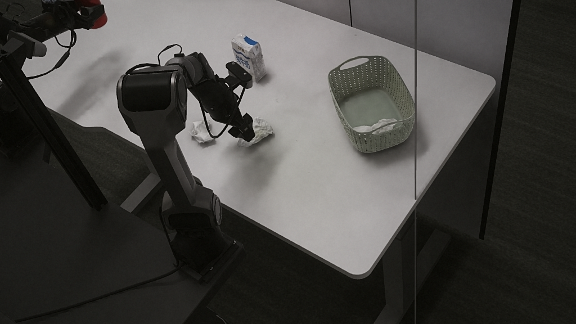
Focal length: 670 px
**What's the z-distance of the green basket at <371, 102> from the camera? I need it in m.**
1.54 m.

**What's the distance from my viewpoint to the surface at <7, 292>? I need it in m.**
1.36 m.

**Okay, the surface at <462, 260> versus the surface at <38, 156>: which one's closer to the camera?**
The surface at <38, 156>.

